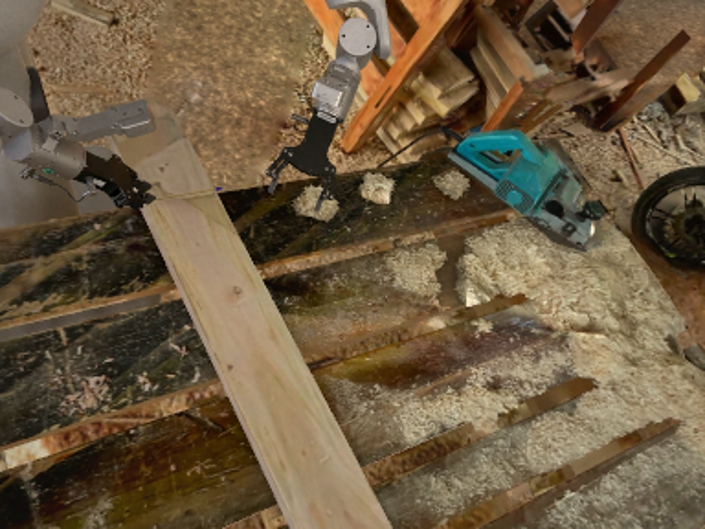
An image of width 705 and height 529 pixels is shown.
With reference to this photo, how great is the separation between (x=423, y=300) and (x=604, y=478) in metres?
0.468

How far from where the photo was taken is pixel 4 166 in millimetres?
1231

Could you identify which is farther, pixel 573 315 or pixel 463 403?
pixel 573 315

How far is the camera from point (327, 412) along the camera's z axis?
89.8cm

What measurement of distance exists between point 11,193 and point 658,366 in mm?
1444

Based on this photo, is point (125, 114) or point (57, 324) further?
point (57, 324)

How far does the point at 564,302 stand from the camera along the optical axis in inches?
46.04

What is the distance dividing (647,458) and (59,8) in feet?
7.999

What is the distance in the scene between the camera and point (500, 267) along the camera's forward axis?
118.2cm

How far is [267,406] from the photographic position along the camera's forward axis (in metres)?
0.875

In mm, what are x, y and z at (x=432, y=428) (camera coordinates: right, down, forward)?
(141, 289, 980)

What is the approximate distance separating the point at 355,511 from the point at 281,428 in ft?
0.539

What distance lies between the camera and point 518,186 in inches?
47.37

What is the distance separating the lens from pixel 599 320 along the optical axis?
1.173 meters

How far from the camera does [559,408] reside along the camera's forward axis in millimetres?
1072

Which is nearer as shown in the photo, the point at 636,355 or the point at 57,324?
the point at 636,355

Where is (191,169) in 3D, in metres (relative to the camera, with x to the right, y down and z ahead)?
(-0.301, -0.178, 1.054)
